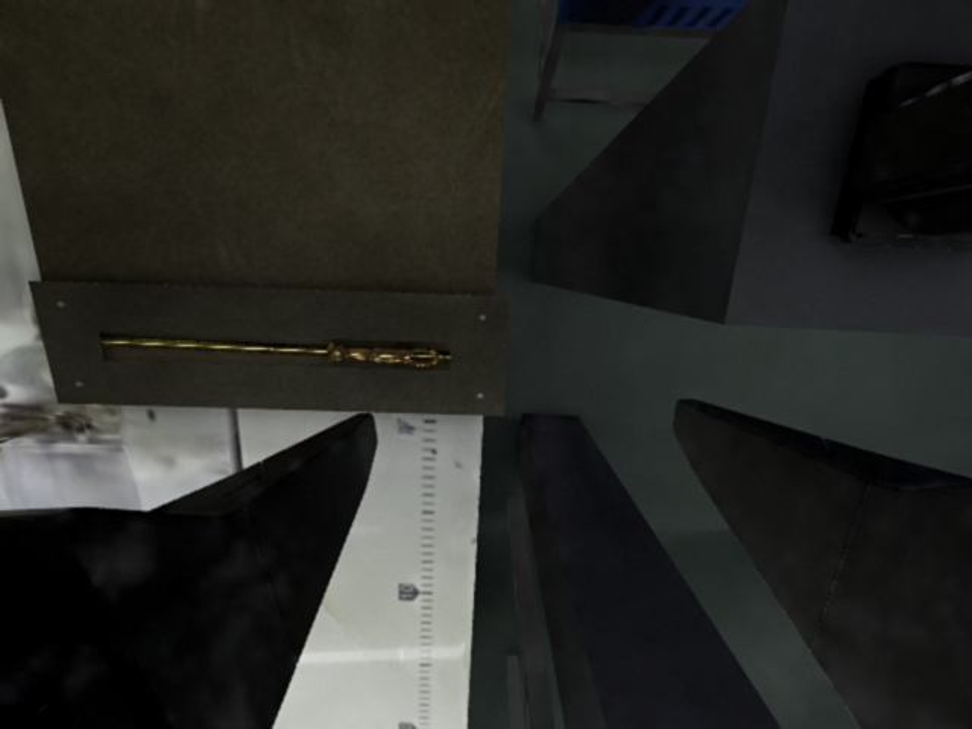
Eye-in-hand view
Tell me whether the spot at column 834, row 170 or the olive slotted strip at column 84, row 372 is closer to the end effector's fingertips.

The spot at column 834, row 170

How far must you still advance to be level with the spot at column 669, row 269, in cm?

13.7 cm

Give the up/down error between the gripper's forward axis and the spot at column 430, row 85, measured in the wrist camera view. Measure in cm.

Up 10.5 cm

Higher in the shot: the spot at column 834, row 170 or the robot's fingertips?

The spot at column 834, row 170

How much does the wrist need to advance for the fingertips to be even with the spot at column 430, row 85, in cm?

7.8 cm

